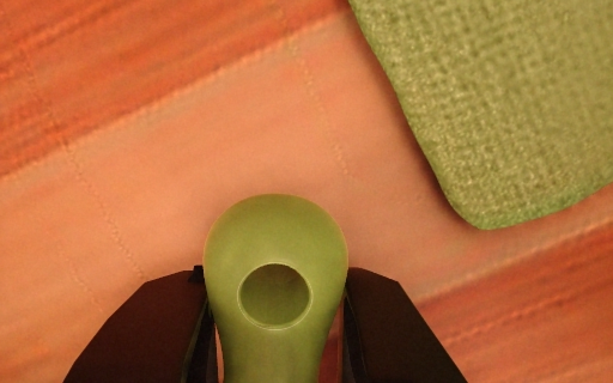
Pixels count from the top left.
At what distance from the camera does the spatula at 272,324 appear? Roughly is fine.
About 4in
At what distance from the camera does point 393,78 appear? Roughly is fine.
About 5in
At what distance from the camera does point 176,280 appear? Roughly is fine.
About 4in
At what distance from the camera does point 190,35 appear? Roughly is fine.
About 5in
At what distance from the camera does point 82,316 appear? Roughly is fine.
About 6in
